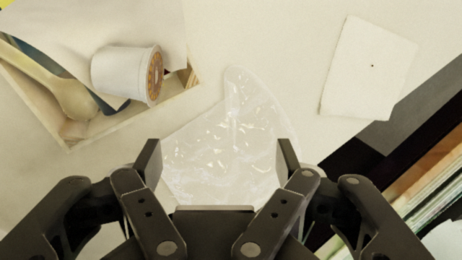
### State whether the spot at 247,67 appears left or right of the gripper.
Right.

### Teleop check — nudging the hand 2 inches forward, would it still be short of the beige spoon at 76,106? True or false?
True.

### how far to the white coffee pod from gripper tips in each direction
Left: 2.7 inches, then up: 1.5 inches, then forward: 2.3 inches.

### Please find the distance between the spot at 29,49 and the gripper's fingertips.
7.2 inches.

### How far left/right must the TCP travel to sit in line with the beige spoon at 76,106?
Left: 5.5 inches.

### Does the spot at 17,145 sit on the left-hand side of the gripper in this picture? True or false?
True.

